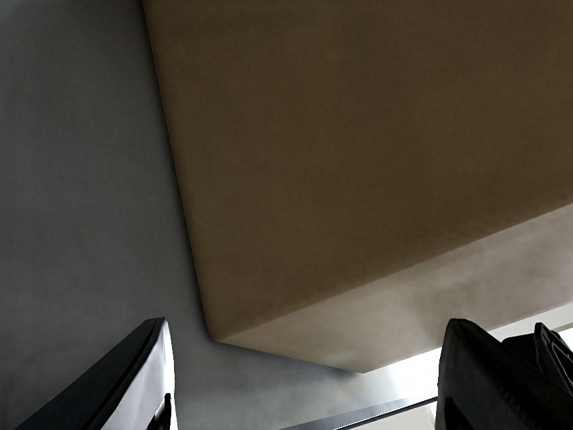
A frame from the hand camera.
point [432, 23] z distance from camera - 15 cm
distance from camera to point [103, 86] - 15 cm
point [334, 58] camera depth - 16 cm
